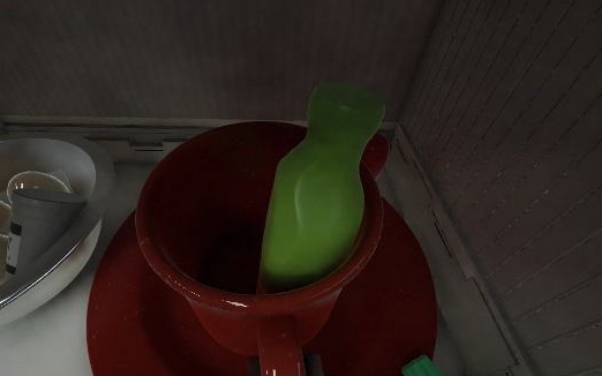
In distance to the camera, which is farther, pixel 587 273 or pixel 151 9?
pixel 151 9

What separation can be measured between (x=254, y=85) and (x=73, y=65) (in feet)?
0.573

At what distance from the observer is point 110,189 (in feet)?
0.617

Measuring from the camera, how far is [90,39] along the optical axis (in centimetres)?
22.7

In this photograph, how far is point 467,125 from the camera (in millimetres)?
201

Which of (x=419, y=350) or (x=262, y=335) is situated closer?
(x=262, y=335)

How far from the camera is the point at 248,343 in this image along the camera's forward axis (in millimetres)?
108

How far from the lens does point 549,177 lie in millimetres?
144

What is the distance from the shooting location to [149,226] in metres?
0.083

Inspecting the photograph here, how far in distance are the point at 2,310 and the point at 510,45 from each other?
1.103ft

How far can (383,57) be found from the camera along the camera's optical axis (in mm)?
259

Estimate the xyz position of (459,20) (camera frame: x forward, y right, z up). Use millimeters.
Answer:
(212, 113, 122)

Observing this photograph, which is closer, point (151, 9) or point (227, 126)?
point (227, 126)

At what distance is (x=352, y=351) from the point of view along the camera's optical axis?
0.186 meters

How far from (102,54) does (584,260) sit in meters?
0.359

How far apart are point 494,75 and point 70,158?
0.335 m

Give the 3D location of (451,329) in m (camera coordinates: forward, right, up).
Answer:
(0.208, 0.106, -0.102)
